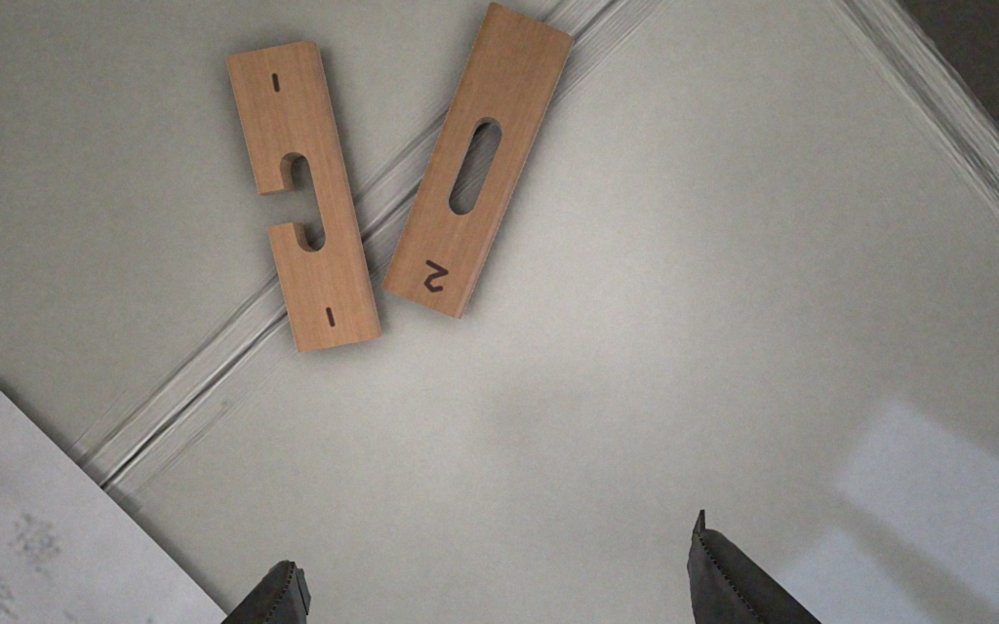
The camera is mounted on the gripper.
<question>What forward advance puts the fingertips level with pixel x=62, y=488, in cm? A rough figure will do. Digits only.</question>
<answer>8</answer>
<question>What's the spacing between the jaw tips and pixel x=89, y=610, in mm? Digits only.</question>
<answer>186</answer>
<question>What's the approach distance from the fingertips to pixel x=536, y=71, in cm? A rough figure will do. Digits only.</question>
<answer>11</answer>
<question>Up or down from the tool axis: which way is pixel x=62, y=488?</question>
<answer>down</answer>
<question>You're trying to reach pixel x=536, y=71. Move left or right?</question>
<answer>right</answer>
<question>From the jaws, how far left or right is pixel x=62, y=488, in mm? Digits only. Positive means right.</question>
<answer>-149</answer>
